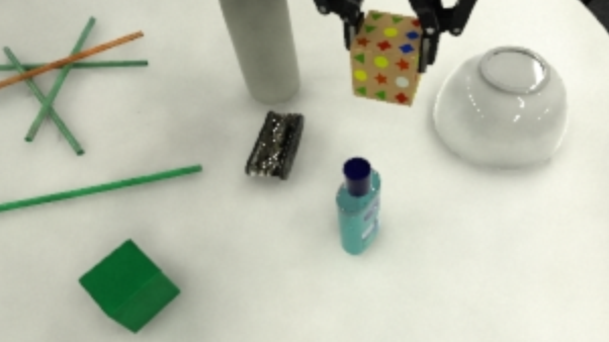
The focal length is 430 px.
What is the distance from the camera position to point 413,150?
488 mm

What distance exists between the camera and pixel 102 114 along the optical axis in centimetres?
58.5

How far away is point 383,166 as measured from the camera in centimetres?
48.0

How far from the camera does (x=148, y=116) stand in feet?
1.880

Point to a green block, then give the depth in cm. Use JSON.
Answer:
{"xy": [114, 280], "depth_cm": 38.9}

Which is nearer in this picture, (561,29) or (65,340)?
(65,340)

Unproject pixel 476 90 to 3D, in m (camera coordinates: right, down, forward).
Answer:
(0.183, -0.086, 0.437)

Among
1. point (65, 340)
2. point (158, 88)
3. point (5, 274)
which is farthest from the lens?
point (158, 88)

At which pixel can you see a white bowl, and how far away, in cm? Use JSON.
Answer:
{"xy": [520, 116], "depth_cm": 41.5}

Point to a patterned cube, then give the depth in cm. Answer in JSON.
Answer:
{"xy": [383, 65], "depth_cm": 34.3}

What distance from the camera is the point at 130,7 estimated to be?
72.4 centimetres

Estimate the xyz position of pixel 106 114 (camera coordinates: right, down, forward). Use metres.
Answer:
(-0.243, -0.072, 0.584)

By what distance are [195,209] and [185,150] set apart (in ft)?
0.280

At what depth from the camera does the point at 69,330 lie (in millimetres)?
422

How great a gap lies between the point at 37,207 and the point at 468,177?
1.530 ft

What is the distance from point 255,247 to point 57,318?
184 millimetres

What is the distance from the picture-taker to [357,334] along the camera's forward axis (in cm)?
38.0

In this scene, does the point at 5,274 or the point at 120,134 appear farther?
the point at 120,134

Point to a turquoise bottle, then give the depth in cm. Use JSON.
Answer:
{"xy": [361, 221], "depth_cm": 37.1}

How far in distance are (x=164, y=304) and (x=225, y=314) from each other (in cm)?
5.6

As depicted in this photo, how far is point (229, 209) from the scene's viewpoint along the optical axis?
0.475 meters
